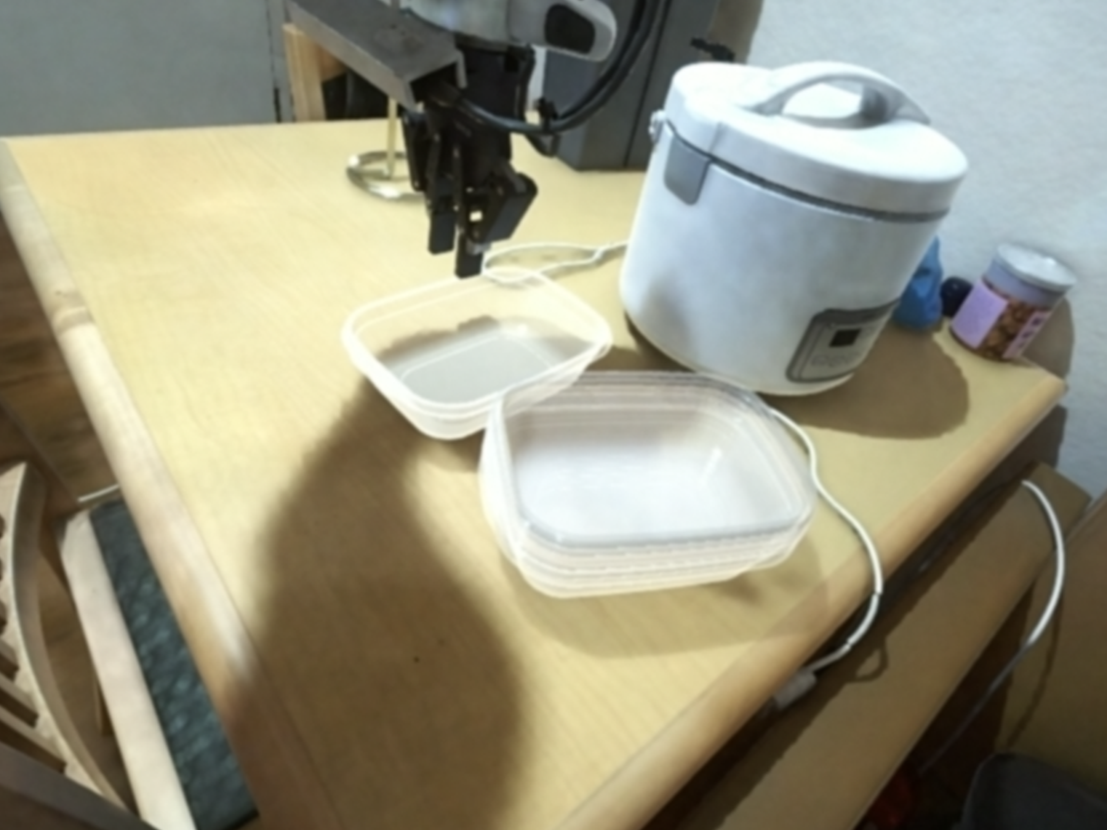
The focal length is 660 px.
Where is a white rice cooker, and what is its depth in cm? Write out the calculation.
Location: (808, 251)
Edges: (688, 367), (854, 65)
Apparent size = √((854 − 688)² + (367 − 65)²) = 345 px
Real size ≈ 28.4 cm
Depth = focal length × real size ÷ apparent size = 660 × 28.4 ÷ 345 = 54.3 cm
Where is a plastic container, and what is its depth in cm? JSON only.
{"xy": [624, 445], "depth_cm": 49.3}
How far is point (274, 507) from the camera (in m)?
0.426
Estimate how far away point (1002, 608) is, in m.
0.598
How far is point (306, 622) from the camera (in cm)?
37.3
